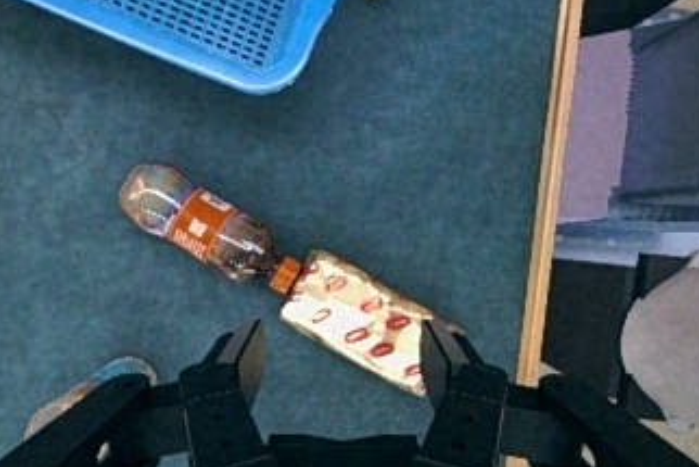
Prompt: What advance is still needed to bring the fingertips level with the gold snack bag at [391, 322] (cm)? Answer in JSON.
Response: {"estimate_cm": 22}

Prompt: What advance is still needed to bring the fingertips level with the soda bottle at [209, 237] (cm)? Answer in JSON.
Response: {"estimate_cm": 20}

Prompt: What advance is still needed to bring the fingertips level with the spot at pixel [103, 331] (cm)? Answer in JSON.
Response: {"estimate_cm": 23}

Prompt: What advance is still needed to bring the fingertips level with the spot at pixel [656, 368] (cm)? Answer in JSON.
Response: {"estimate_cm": 23}

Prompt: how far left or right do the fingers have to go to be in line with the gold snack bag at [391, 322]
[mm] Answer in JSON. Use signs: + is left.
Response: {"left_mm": -47}

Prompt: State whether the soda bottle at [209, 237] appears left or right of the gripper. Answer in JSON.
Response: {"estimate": "left"}

